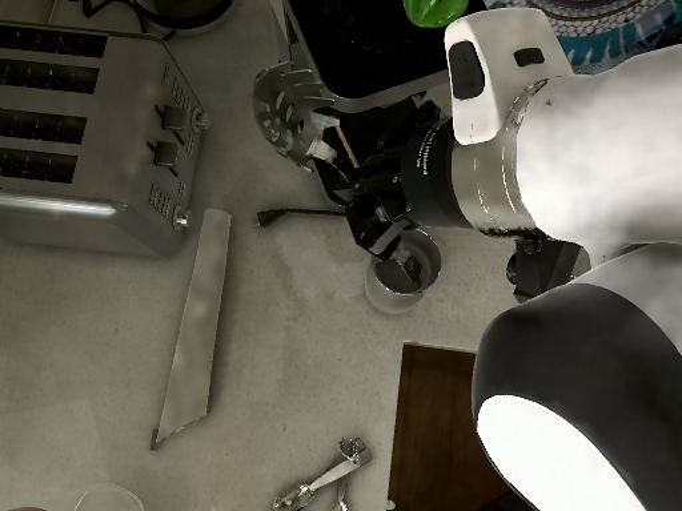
The distance from the camera to the silver toaster seen at <131, 164> is 63.7 cm.
The direct distance between the black power cord seen at <265, 221> and the silver pasta spoon seen at <276, 84> works out to 41.1 cm.
The distance from the camera to the measuring spoons seen at <284, 501> comes out to 72.2 cm.
Depth-wise, of the black power cord seen at <265, 221> and the silver pasta spoon seen at <276, 84>, the nearer is the silver pasta spoon.
